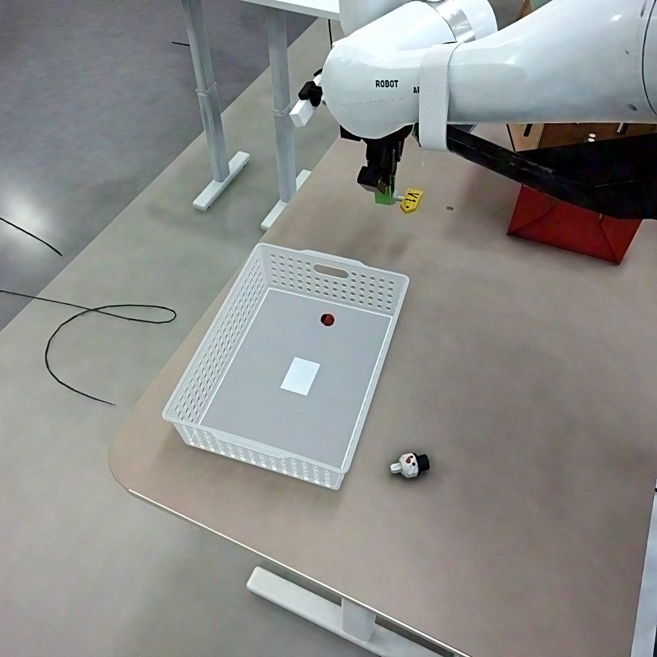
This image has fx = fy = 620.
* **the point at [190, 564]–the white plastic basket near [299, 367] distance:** 0.98 m.
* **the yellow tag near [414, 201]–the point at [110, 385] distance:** 1.33 m.
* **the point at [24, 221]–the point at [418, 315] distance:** 2.00 m.
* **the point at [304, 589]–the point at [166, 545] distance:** 0.38 m.
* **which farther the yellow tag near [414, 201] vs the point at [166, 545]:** The point at [166, 545].
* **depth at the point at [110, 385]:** 1.88 m.
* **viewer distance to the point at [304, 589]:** 1.47 m.
